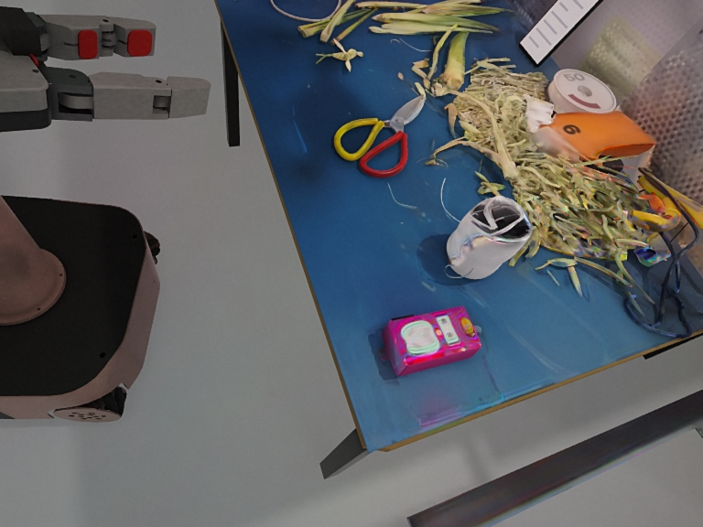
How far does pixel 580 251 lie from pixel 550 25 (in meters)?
0.490

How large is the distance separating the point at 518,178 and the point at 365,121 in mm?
249

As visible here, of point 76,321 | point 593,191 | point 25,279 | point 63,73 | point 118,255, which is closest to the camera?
point 63,73

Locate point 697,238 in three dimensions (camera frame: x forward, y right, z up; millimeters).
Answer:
(588, 465, 34)

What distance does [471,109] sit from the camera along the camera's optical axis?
73.0 cm

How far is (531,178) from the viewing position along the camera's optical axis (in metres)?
0.662

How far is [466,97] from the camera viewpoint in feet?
2.358

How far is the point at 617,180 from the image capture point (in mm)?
673

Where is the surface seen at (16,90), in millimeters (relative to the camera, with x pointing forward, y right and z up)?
(360, -277, 143)

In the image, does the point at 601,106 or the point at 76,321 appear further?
the point at 76,321

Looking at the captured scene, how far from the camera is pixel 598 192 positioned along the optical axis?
660mm

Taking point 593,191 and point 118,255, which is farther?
point 118,255

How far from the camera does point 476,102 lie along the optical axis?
711mm

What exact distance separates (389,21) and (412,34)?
50 millimetres

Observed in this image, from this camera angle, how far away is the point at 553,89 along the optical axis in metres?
0.741

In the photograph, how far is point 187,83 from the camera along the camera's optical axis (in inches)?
18.55

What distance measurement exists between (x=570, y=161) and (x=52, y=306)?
41.81 inches
